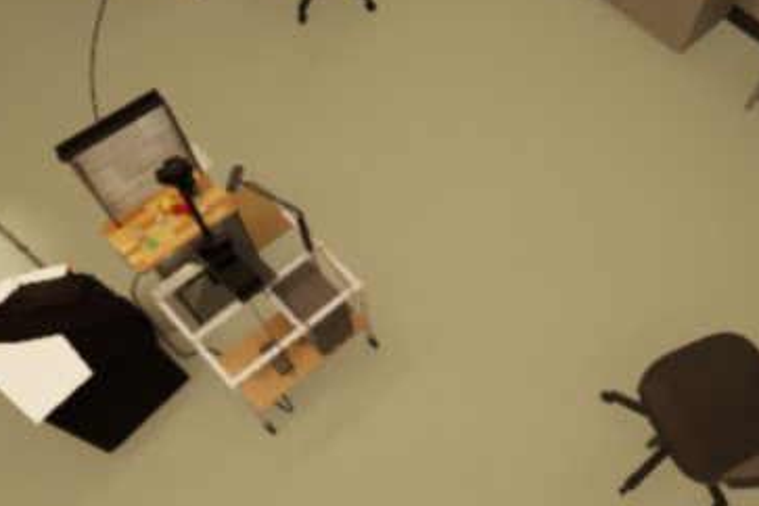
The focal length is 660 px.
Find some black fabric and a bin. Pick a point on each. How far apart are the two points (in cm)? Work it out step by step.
Black fabric: at (36, 300), depth ≈ 219.2 cm
Bin: at (128, 381), depth ≈ 231.8 cm
Difference in the image plane ≈ 37.0 cm
Depth difference = 231.8 - 219.2 = 12.6 cm
Total distance = √(difference in the image plane² + depth difference²) = √(37.0² + 12.6²) = 39.1 cm
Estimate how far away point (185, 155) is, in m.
2.36
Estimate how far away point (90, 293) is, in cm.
222.3
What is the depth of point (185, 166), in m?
1.95
